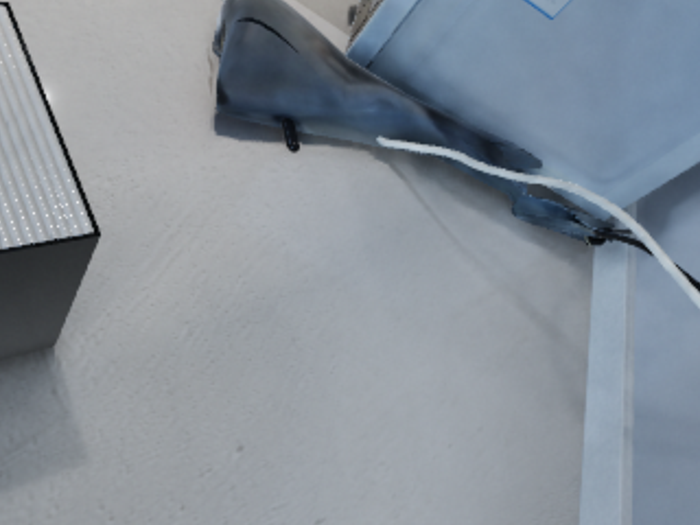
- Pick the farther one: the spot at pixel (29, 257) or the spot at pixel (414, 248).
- The spot at pixel (414, 248).
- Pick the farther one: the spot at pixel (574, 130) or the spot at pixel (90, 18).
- The spot at pixel (574, 130).
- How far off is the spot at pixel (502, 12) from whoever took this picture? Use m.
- 0.571 meters.
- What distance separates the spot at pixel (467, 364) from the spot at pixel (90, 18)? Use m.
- 0.423 meters.
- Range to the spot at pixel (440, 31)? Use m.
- 0.595 meters.
